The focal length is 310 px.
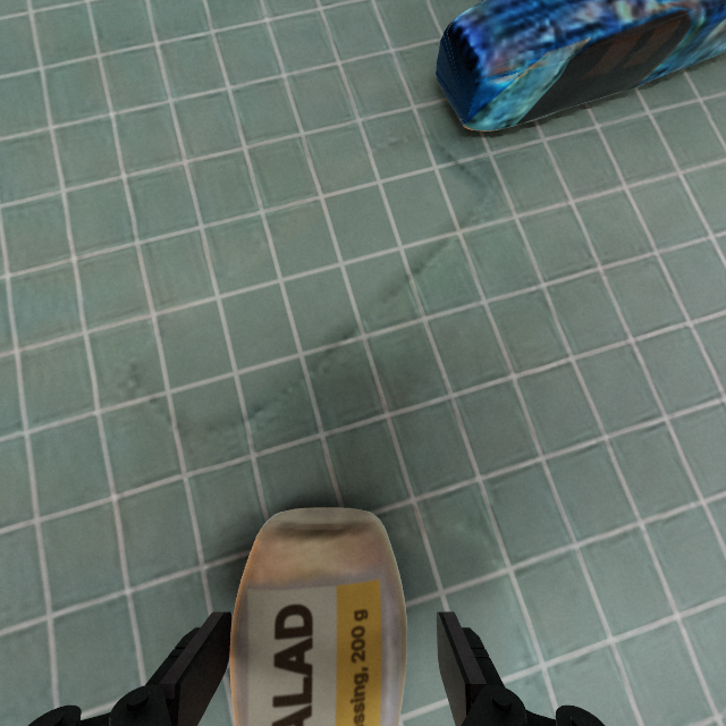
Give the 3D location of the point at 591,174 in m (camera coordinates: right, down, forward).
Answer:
(0.149, -0.123, 0.204)

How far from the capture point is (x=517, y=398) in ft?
0.588

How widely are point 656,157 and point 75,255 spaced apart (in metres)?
0.374

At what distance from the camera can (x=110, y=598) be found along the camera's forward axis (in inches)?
6.26

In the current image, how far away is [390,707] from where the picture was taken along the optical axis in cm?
12.4

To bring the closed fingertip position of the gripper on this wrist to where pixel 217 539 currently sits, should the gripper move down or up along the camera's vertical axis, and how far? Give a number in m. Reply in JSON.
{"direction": "up", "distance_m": 0.021}

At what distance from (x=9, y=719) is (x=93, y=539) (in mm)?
85

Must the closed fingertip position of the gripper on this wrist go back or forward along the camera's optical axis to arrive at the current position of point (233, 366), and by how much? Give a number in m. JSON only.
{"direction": "forward", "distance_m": 0.044}

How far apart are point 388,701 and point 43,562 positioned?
0.181 m

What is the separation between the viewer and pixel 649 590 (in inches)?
6.47

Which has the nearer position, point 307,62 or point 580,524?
point 580,524

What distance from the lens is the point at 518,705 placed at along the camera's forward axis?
0.086m

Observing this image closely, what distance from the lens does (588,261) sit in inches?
7.63

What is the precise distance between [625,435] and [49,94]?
1.366 feet

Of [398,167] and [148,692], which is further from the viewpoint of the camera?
[398,167]

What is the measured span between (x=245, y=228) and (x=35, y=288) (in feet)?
0.416

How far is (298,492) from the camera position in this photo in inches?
6.65

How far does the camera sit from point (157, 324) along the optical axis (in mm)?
182

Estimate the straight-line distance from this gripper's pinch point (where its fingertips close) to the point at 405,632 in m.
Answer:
0.030

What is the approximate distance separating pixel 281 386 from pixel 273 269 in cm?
7.1

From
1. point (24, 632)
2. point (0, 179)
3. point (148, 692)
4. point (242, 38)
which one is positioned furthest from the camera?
point (242, 38)

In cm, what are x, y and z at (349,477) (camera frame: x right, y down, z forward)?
(-0.7, 6.2, 17.1)

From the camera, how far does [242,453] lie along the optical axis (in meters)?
0.172

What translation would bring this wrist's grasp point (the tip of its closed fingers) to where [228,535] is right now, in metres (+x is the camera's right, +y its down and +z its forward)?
(-0.059, -0.022, 0.030)

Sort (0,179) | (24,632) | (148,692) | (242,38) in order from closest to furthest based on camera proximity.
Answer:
(148,692)
(24,632)
(0,179)
(242,38)

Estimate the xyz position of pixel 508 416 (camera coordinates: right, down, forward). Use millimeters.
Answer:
(83, 31, 178)

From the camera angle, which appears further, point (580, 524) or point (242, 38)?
point (242, 38)
